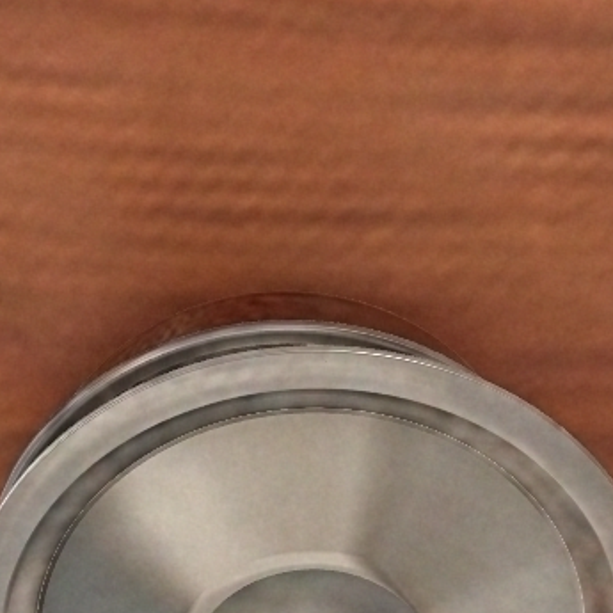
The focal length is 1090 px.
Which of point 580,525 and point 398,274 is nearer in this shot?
point 580,525

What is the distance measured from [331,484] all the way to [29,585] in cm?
4.6

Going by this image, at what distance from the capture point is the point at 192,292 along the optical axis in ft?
0.62

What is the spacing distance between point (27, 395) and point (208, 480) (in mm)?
59

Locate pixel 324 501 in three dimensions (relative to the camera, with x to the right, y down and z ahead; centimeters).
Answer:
(0.2, 2.7, 14.9)

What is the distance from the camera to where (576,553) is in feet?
0.51

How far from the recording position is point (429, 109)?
0.18m

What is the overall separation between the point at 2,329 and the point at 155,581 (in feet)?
0.20

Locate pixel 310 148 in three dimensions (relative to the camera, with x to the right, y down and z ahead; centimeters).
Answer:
(0.1, -2.6, 18.0)

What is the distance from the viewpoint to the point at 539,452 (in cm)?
14.6

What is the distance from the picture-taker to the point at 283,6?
17.2cm

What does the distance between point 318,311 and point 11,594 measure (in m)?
0.06

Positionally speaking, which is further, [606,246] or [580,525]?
[606,246]

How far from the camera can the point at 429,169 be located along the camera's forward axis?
0.18 meters

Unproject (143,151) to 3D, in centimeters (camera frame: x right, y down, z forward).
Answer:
(-2.7, -2.5, 17.9)

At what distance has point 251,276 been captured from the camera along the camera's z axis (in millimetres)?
188

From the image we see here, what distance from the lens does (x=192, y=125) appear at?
7.01 inches

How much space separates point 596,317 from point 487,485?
0.05m

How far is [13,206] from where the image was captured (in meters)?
0.18
